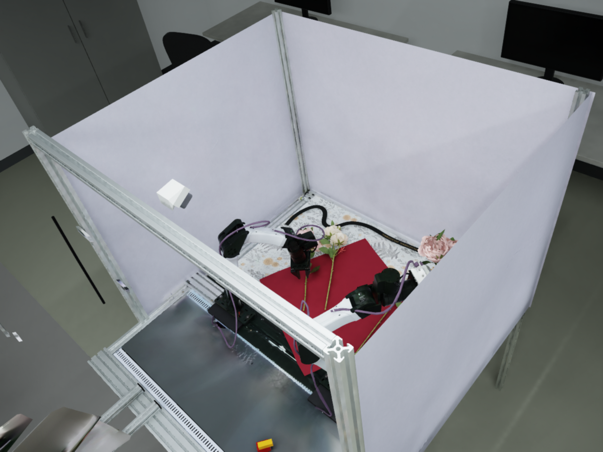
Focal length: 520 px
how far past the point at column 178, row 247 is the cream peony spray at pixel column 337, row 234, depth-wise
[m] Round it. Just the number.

1.2

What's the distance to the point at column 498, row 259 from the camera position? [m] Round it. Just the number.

1.4

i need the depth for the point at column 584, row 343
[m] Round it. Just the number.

2.7

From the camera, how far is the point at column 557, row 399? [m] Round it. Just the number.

2.6

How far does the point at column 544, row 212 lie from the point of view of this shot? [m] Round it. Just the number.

1.6

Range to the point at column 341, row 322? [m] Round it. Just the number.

1.6

